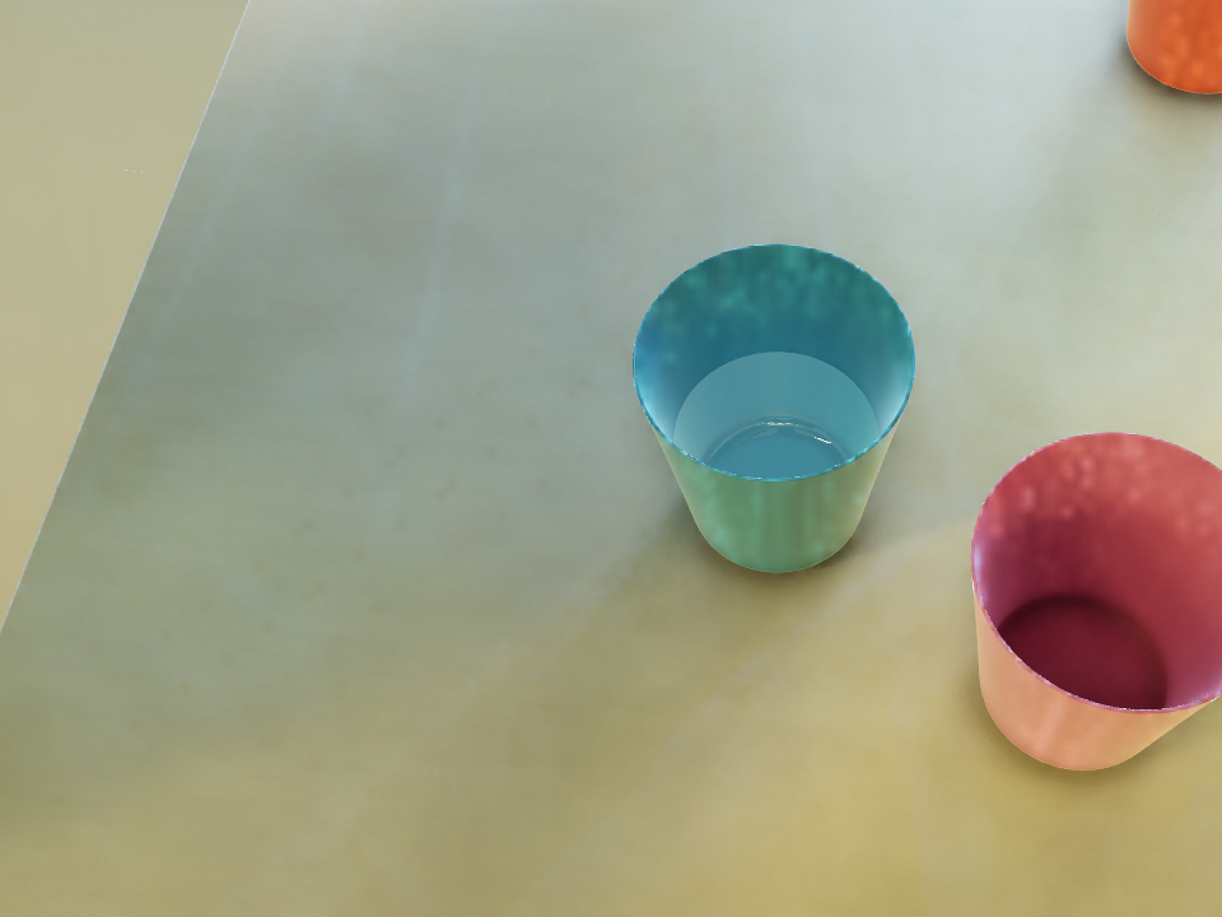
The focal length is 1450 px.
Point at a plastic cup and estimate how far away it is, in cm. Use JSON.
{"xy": [1100, 587], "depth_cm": 42.9}
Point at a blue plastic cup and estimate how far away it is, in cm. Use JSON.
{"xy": [792, 333], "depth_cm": 43.4}
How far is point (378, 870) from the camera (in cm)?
40.7
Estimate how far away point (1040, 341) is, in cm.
48.6
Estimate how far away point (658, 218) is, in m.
0.52
